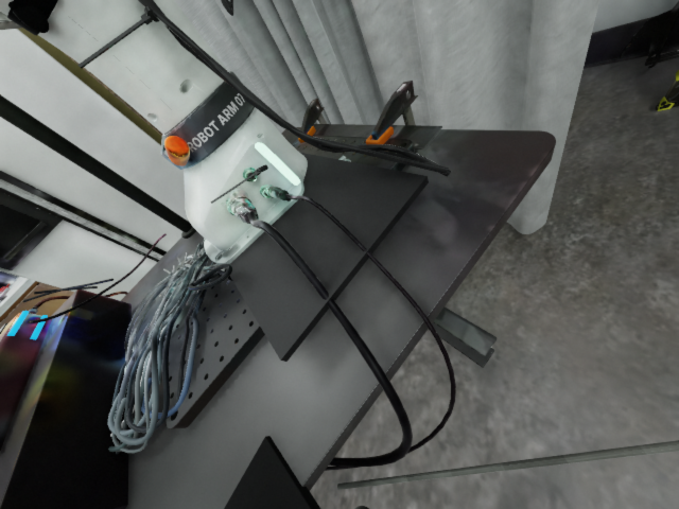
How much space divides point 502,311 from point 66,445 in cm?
108.5

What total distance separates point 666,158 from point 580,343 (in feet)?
2.611

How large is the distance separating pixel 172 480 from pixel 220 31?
1.053m

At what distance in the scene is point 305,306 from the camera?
8.06 inches

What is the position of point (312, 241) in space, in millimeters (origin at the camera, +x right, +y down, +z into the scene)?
(-30, -15, 246)

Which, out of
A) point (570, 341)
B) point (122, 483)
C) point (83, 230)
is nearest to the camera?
point (122, 483)

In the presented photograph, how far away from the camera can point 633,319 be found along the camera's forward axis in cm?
66.3

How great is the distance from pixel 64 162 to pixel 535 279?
79.44 inches

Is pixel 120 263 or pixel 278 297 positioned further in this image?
pixel 120 263

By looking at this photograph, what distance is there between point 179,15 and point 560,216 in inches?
49.35

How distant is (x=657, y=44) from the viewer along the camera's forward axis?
0.958m

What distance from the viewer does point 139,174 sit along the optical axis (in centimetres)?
114.8

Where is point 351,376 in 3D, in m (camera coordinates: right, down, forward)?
(0.011, 0.107, 0.192)

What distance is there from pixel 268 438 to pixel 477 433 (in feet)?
2.700

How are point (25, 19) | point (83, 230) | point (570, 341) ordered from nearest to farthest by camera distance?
point (25, 19) → point (570, 341) → point (83, 230)

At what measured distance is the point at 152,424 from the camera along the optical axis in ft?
0.793

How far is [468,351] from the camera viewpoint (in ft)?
2.440

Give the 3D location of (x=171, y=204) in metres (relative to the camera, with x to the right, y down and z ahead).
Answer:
(-0.977, -0.293, 1.276)

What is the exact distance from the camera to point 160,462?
0.791 feet

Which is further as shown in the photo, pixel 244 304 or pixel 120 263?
pixel 120 263

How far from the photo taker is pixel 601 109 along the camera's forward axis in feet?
3.377

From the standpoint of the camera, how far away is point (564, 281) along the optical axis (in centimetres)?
78.4

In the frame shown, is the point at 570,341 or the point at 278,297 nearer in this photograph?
the point at 278,297
